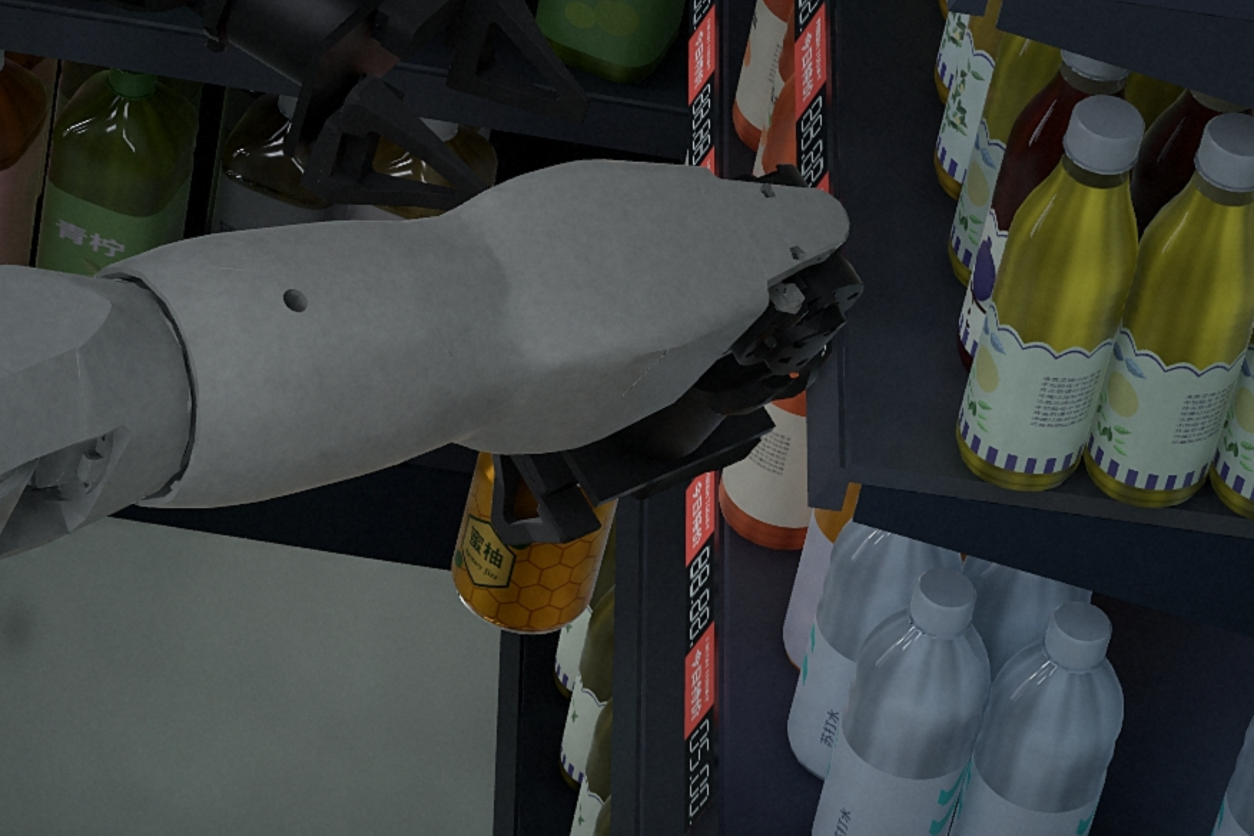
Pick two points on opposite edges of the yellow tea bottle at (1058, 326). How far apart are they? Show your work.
True size: about 5.9 cm
Opposite edges: (987, 307), (1113, 342)
Size in the image = sqrt((1113 - 987)^2 + (342 - 307)^2) = 131 px
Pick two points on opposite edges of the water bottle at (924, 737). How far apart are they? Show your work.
True size: about 6.6 cm
Opposite edges: (842, 715), (971, 751)
Size in the image = sqrt((971 - 842)^2 + (751 - 715)^2) = 134 px
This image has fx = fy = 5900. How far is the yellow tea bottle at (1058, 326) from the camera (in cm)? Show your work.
Depth = focal length * true size / size in the image = 5900 * 5.9 / 131 = 265.7 cm
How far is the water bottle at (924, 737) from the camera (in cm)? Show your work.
Depth = focal length * true size / size in the image = 5900 * 6.6 / 134 = 290.6 cm
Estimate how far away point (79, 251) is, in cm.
402.9
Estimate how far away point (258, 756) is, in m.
4.00
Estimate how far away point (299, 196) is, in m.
3.97
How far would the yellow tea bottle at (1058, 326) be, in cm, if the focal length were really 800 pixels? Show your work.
Depth = focal length * true size / size in the image = 800 * 5.9 / 131 = 36.0 cm
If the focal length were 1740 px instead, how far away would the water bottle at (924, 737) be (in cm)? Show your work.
Depth = focal length * true size / size in the image = 1740 * 6.6 / 134 = 85.7 cm
